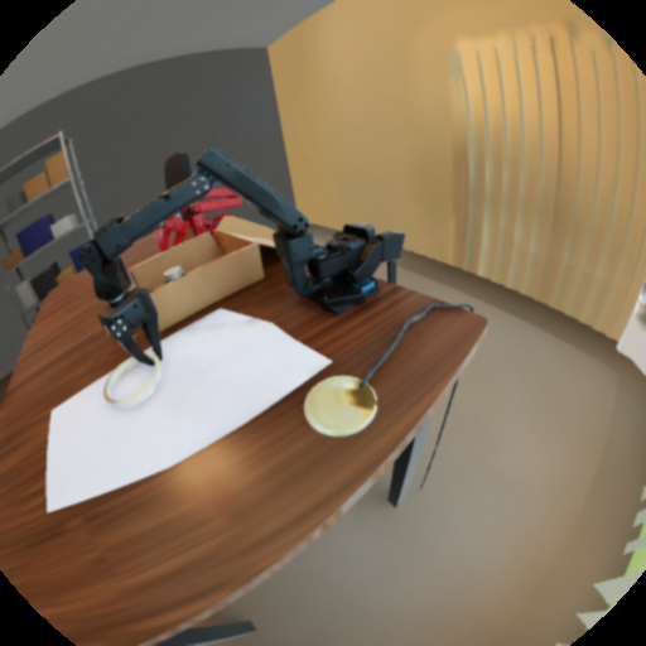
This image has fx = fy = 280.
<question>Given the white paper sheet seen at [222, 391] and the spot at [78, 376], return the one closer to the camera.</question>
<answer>The white paper sheet seen at [222, 391].</answer>
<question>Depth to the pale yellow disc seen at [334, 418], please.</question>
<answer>22.7 centimeters.</answer>
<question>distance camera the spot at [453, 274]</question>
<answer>187.1 centimeters.</answer>
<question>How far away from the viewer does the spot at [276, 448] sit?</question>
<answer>21.5 centimeters.</answer>
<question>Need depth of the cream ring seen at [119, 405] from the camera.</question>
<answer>25.5 centimeters.</answer>
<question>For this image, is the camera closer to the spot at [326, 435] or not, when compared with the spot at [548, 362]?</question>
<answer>Yes.</answer>
